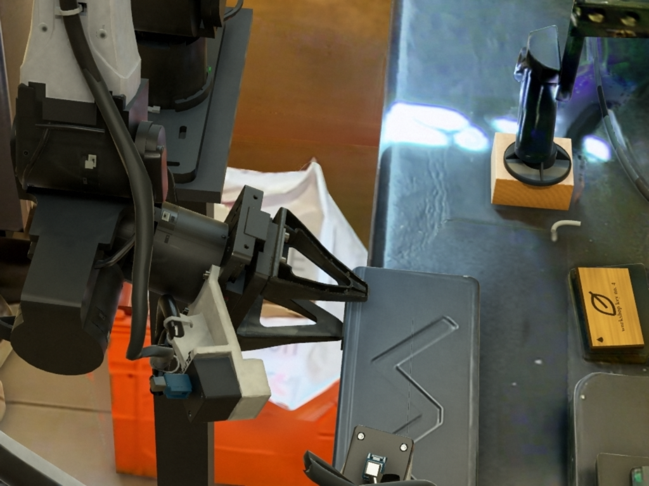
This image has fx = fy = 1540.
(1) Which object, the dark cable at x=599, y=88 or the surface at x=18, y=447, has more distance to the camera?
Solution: The dark cable at x=599, y=88 is deeper.
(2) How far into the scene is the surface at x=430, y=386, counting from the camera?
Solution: Approximately 0.978 m.
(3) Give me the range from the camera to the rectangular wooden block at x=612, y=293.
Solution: Roughly 1.056 m.
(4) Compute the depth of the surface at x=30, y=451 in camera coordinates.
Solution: Roughly 0.540 m.
